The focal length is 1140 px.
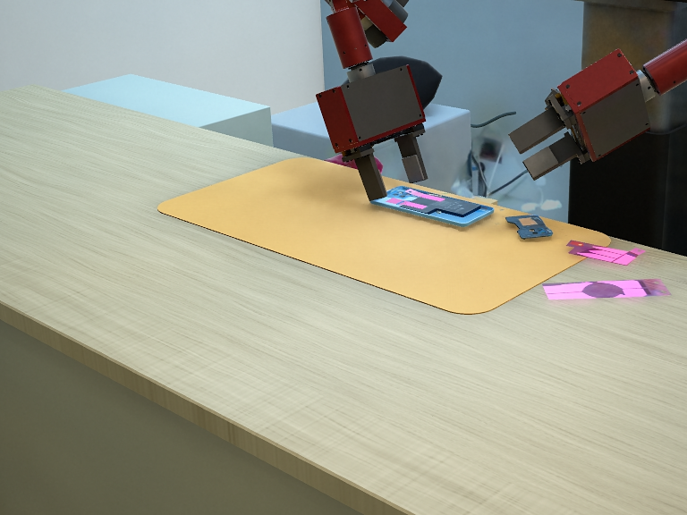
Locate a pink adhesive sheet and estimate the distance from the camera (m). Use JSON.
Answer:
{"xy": [621, 285], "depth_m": 1.286}

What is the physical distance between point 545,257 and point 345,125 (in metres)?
0.319

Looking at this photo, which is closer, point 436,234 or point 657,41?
point 436,234

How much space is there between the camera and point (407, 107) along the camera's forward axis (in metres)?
1.566

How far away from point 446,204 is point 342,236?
6.35 inches

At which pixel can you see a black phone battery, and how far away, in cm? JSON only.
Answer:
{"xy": [460, 210], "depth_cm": 150.4}

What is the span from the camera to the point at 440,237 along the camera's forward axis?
1445 millimetres

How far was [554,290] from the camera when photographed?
1.282 meters

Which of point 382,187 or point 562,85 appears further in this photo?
point 382,187

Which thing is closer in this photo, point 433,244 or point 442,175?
point 433,244

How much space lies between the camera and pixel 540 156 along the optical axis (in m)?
1.431

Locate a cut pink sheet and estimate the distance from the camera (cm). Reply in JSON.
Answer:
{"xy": [618, 254], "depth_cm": 136.6}

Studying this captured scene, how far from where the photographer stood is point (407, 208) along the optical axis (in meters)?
1.520

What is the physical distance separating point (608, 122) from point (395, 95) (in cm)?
31.4

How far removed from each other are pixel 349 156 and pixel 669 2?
49.0 cm

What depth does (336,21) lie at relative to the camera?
4.974ft

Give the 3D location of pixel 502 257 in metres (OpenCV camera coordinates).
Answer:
(0.192, -0.001, 1.377)

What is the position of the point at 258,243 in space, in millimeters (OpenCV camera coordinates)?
(-109, -18, 1451)

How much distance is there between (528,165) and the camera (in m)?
1.432

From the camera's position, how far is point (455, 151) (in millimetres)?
2670
